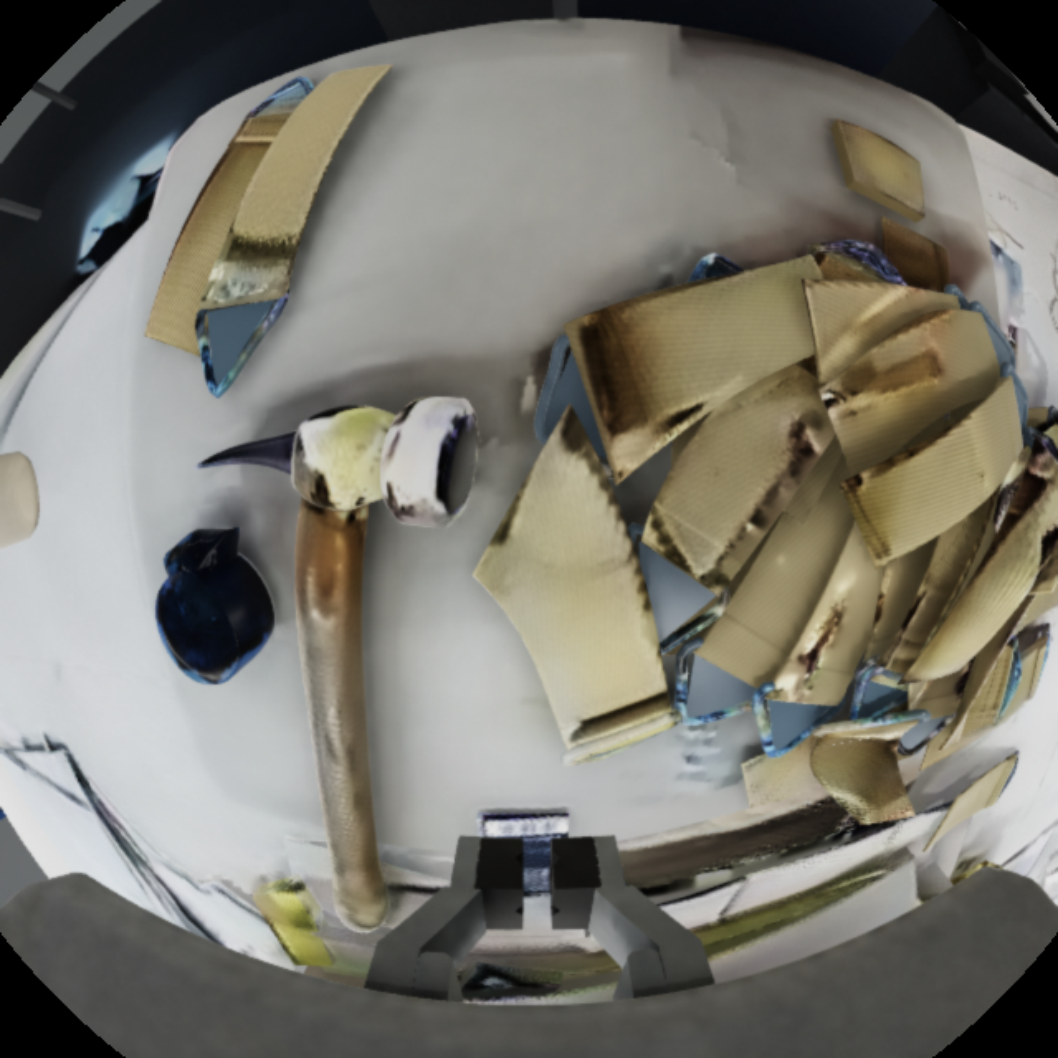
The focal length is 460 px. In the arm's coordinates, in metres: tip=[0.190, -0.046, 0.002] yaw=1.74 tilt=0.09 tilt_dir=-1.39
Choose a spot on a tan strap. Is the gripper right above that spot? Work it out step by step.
Tan strap: at (1007, 551)
Spot straight below the gripper: (551, 700)
Error right in the picture ≈ 0.166 m
Error up in the picture ≈ 0.066 m
Picture right, in the arm's axes = (cos(yaw), sin(yaw)) = (cos(1.74), sin(1.74)) = (-0.168, 0.986)
Picture up, in the arm's axes = (-sin(yaw), cos(yaw)) = (-0.986, -0.168)
Move = error right × picture right + error up × picture up = 0.166 × (-0.168, 0.986) + 0.066 × (-0.986, -0.168) = (-0.093, 0.153) m
Goal = tip + move = (0.190, -0.046) + (-0.093, 0.153) = (0.097, 0.107) m
Length of the move = √((-0.093)² + 0.153²) = 0.179 m
Lined up (within 0.02 m)? 0.179 ≥ 0.02, so no
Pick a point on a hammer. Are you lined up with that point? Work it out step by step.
Hammer: at (412, 458)
Spot straight below the gripper: (551, 700)
Error right in the picture ≈ -0.036 m
Error up in the picture ≈ 0.088 m
Picture right, in the arm's axes = (cos(yaw), sin(yaw)) = (cos(1.74), sin(1.74)) = (-0.168, 0.986)
Picture up, in the arm's axes = (-sin(yaw), cos(yaw)) = (-0.986, -0.168)
Move = error right × picture right + error up × picture up = -0.036 × (-0.168, 0.986) + 0.088 × (-0.986, -0.168) = (-0.081, -0.050) m
Goal = tip + move = (0.190, -0.046) + (-0.081, -0.050) = (0.109, -0.096) m
Length of the move = √((-0.081)² + (-0.050)²) = 0.095 m
Lined up (within 0.02 m)? 0.095 ≥ 0.02, so no
